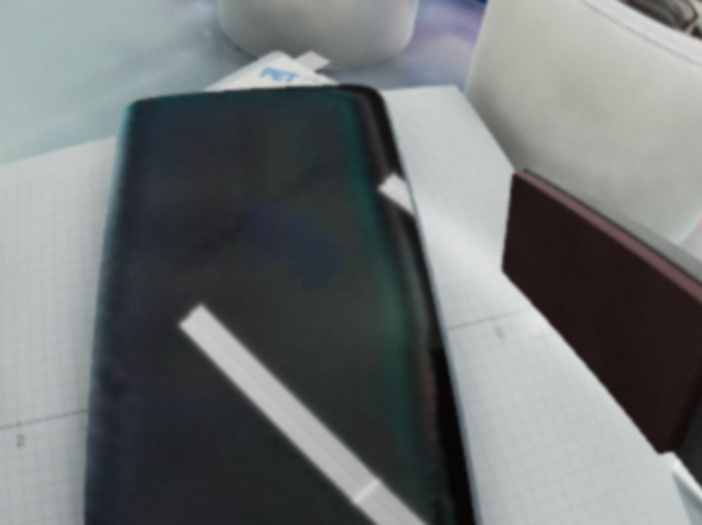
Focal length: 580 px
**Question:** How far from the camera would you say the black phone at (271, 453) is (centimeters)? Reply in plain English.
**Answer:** That's 10.1 cm.

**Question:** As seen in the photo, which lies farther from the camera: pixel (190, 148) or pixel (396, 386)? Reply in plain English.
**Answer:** Pixel (190, 148) is further away.

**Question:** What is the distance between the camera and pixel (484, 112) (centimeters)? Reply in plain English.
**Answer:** Somewhere near 19.9 cm.

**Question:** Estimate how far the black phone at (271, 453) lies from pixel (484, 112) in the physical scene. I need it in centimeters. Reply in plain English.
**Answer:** Looks like 14.6 cm.

